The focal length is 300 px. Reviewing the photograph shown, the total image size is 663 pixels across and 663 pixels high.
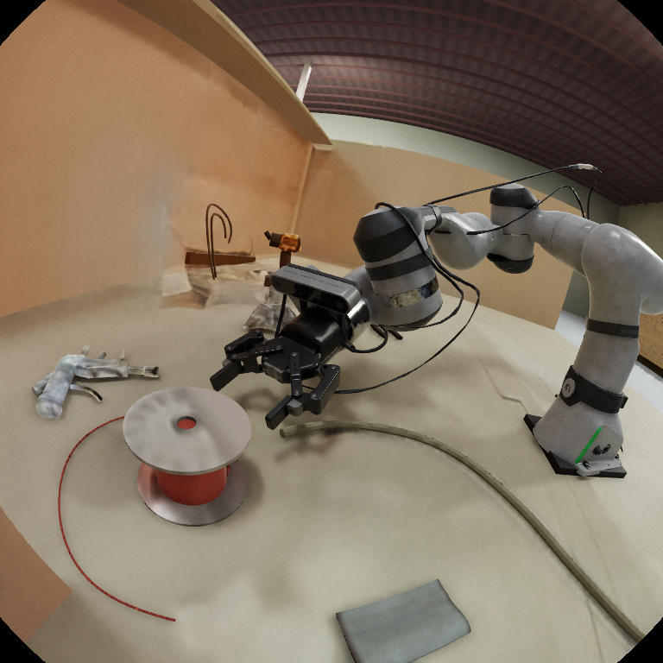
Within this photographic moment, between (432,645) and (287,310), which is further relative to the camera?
(287,310)

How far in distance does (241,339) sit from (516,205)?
602 millimetres

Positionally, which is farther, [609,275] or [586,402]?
[586,402]

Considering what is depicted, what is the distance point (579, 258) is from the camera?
0.42m

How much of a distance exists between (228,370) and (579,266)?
0.62 metres

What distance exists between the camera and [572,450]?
359 millimetres

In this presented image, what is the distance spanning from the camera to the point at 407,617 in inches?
6.13

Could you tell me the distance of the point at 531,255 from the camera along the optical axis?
0.58 m

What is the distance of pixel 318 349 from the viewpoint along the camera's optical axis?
1.237 ft

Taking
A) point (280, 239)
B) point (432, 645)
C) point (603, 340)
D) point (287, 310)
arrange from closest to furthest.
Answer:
point (432, 645), point (603, 340), point (287, 310), point (280, 239)

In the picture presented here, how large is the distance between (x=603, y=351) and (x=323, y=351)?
43.5 centimetres

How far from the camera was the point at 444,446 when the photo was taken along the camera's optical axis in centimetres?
38.2

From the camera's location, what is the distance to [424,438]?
39.5cm

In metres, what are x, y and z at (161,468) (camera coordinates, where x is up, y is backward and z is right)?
(-0.099, -0.178, -0.122)

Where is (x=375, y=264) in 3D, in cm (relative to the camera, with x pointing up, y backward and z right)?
(8.9, -39.4, 5.8)

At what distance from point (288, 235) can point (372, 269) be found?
0.72 meters

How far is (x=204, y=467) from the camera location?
7.59 inches
